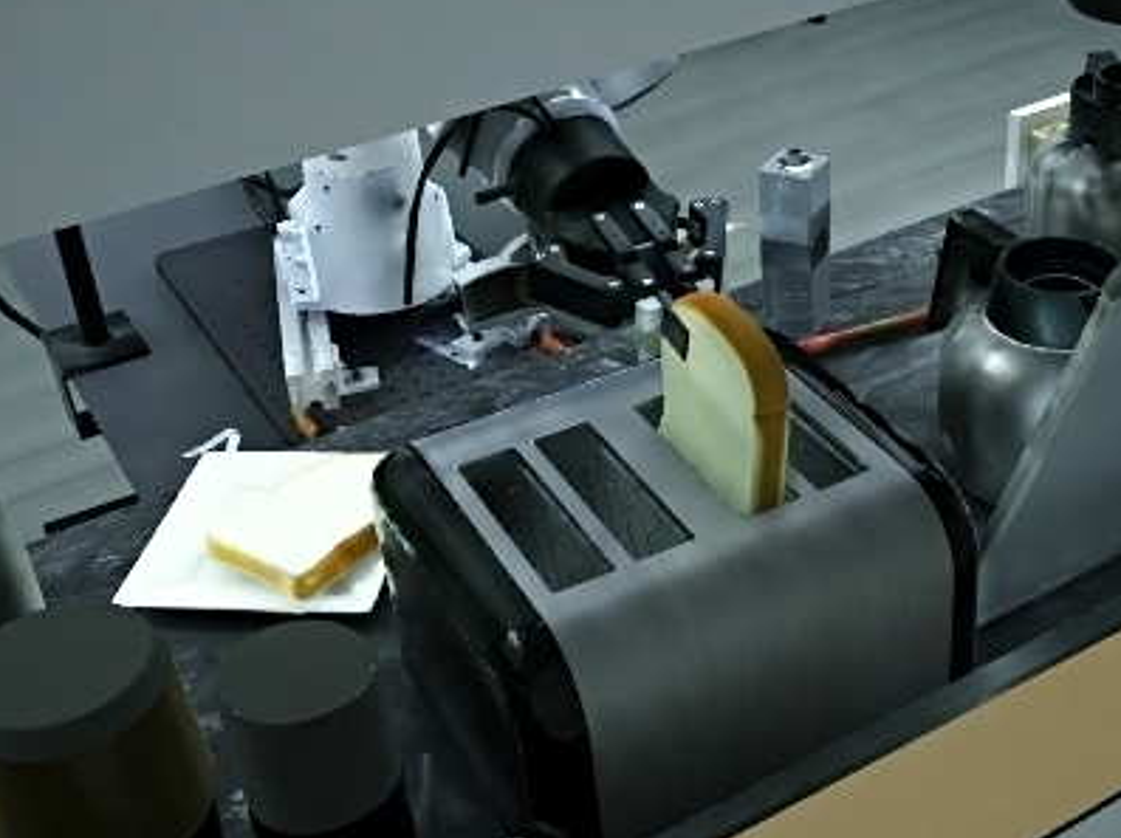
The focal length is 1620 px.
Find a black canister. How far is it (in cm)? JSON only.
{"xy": [309, 757], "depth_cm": 78.2}
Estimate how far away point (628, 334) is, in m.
1.403
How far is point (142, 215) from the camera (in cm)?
192.0
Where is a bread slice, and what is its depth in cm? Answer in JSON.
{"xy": [718, 376], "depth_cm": 86.0}
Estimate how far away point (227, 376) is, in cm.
160.5
